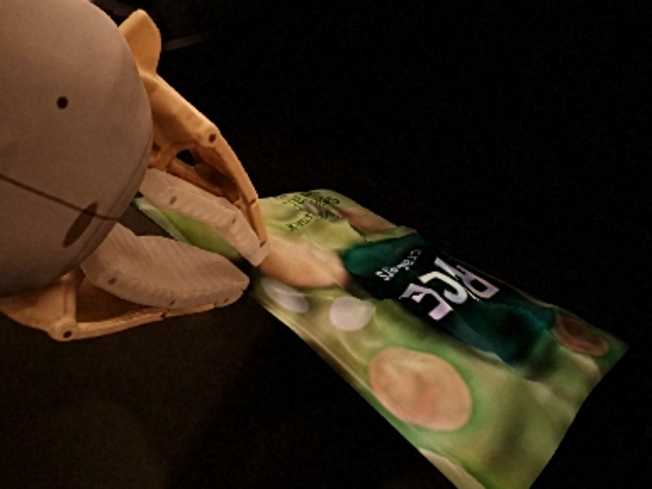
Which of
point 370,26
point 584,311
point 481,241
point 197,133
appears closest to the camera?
point 197,133

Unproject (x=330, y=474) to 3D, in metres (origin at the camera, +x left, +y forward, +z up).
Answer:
(-0.002, 0.300, -0.115)

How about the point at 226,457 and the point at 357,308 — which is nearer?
the point at 357,308

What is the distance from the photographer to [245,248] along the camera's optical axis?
0.24 meters

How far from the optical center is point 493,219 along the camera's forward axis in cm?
49.0

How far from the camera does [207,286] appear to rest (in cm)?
24.0

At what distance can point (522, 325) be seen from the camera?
275 millimetres

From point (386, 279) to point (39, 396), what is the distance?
0.20m

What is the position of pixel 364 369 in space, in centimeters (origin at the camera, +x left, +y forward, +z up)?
(-1.5, 22.9, -4.7)

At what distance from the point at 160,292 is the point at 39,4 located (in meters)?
0.11

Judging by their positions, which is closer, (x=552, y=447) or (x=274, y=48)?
(x=552, y=447)

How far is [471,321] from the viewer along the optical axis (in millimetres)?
275

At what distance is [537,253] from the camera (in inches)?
17.97

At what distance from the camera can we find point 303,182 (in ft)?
1.70

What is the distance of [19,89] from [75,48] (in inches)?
0.67

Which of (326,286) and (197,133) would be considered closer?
(197,133)

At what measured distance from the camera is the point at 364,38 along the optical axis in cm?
56.8

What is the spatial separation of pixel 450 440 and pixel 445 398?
0.02 meters

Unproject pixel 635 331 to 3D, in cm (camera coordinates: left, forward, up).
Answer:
(-20.4, 39.5, -5.7)

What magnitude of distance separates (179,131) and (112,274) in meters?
0.05

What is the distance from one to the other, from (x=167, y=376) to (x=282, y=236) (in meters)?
0.11

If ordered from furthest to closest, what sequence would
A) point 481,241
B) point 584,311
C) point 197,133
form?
point 481,241 > point 584,311 > point 197,133

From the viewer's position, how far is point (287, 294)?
0.26 meters
